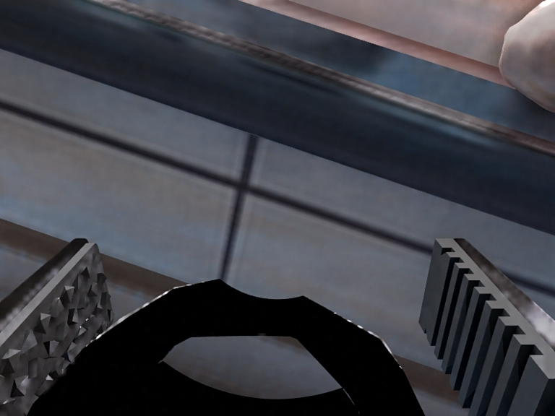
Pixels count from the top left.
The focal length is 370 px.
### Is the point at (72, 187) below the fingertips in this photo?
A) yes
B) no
B

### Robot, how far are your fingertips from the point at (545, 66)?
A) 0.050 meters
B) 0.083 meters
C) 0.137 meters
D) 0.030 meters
B

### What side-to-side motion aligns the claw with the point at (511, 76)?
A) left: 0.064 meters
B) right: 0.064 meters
B

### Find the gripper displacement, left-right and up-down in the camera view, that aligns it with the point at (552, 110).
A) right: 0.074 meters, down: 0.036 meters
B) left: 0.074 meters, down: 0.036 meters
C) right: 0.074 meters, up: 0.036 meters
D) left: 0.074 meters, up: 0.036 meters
C

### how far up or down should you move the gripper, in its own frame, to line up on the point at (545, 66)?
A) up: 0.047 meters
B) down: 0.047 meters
A

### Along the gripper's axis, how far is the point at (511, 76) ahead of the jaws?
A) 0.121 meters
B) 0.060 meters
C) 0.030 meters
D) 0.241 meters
C

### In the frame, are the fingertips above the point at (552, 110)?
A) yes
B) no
B

